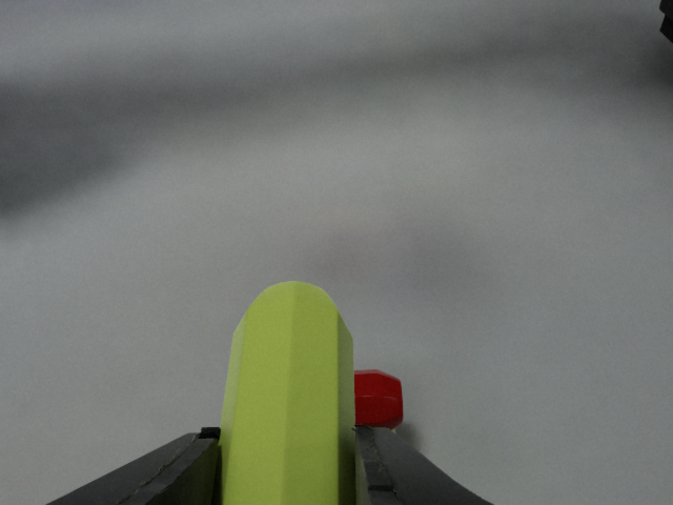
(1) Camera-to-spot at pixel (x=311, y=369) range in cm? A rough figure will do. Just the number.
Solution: 9
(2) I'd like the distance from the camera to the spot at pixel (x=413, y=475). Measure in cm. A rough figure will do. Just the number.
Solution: 6
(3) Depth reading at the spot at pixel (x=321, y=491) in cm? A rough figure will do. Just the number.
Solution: 8
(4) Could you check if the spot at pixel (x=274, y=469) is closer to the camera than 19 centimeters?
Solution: yes
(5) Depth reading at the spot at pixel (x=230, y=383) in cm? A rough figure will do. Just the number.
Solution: 9
